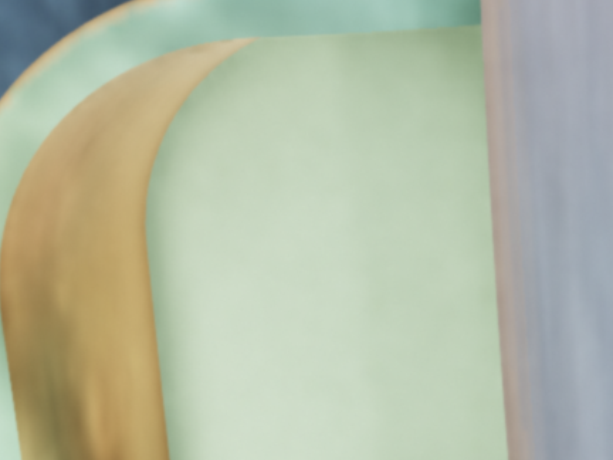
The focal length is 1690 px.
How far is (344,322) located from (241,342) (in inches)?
0.55

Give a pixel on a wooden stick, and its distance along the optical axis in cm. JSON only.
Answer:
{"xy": [579, 422], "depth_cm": 14.0}

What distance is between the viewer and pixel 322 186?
0.717ft

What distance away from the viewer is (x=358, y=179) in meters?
0.218

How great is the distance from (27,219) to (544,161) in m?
0.065

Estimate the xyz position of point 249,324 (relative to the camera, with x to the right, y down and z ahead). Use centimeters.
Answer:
(-0.8, 1.2, 22.4)

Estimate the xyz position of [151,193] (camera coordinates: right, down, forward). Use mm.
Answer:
(-20, -5, 222)

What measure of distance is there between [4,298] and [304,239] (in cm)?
5.3

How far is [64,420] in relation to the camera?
0.627ft

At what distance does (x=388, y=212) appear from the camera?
218mm

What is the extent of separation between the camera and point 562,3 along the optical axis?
0.134 meters

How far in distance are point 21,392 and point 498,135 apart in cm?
6.5

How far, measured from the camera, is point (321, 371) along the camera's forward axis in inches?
8.79

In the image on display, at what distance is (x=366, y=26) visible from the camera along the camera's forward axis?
16.4 cm

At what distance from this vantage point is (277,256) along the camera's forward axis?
0.726 ft
